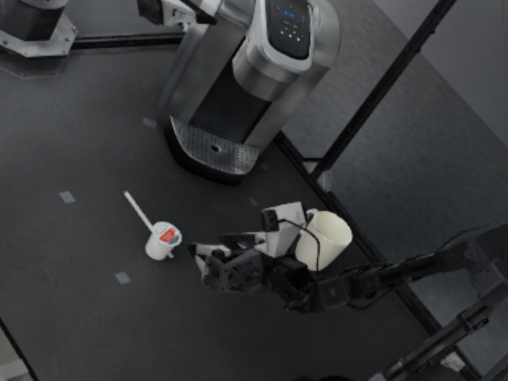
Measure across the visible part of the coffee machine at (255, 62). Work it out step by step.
True size ≈ 25.6 cm
Edges: (187, 30), (312, 90)
Size in the image = √((312 - 187)² + (90 - 30)²) = 139 px
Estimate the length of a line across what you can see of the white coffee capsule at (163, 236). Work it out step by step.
True size ≈ 5.9 cm
Edges: (147, 253), (173, 227)
Size in the image = √((173 - 147)² + (253 - 227)²) = 37 px
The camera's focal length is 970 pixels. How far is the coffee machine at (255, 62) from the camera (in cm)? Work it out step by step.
Distance from the camera = focal length × true size / size in the image = 970 × 25.6 / 139 = 178.6 cm
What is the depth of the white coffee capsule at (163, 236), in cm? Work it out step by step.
Distance from the camera = focal length × true size / size in the image = 970 × 5.9 / 37 = 154.7 cm
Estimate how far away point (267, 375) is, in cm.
152.5
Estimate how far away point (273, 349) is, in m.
1.571
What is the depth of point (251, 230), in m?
1.750
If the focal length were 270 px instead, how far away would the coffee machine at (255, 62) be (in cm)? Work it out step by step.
Distance from the camera = focal length × true size / size in the image = 270 × 25.6 / 139 = 49.7 cm
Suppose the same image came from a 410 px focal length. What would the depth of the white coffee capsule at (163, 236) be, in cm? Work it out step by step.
Distance from the camera = focal length × true size / size in the image = 410 × 5.9 / 37 = 65.4 cm
